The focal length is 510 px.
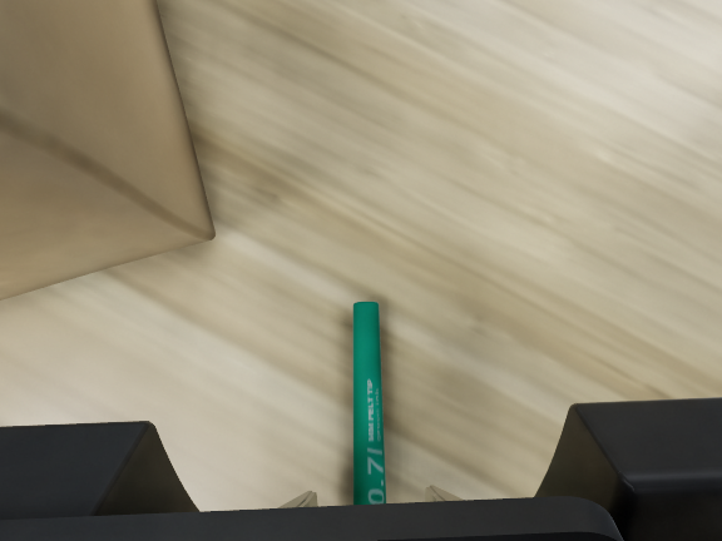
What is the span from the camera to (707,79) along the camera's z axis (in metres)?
0.18

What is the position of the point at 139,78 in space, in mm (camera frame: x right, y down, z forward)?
(-62, -54, 146)

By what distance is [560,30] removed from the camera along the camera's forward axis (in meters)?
0.19

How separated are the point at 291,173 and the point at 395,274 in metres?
0.05

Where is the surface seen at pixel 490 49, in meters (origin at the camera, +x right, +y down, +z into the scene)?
(0.048, -0.081, 0.187)

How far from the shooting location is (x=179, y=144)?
168 millimetres

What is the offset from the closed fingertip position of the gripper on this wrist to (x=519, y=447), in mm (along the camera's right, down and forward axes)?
(49, -10, 16)

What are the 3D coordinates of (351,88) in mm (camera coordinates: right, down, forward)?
(-3, -66, 186)

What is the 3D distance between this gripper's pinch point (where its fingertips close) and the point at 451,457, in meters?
0.03

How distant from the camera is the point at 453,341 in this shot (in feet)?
0.57

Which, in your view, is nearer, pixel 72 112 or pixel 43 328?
pixel 72 112

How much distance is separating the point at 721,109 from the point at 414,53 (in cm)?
11.3

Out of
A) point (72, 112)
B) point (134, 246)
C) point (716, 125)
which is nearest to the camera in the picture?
point (72, 112)

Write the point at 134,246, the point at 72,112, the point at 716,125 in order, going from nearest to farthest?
the point at 72,112
the point at 134,246
the point at 716,125

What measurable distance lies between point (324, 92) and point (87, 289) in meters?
0.11

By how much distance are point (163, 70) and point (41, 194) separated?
0.09m

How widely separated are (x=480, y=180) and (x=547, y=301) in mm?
48

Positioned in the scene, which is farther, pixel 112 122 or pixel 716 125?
pixel 716 125

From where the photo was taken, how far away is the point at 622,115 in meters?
0.18

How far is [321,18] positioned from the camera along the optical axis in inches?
7.47

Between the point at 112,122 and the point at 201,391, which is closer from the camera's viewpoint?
the point at 112,122

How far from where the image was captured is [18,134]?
8.2cm

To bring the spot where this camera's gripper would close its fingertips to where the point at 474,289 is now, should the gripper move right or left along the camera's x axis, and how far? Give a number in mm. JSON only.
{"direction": "right", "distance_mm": 36}

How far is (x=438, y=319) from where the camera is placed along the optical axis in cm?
17.4

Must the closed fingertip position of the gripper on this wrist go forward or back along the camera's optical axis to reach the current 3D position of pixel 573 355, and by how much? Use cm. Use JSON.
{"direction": "forward", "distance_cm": 2.0}

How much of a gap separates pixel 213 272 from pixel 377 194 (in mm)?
62

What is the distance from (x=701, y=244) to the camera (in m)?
0.18
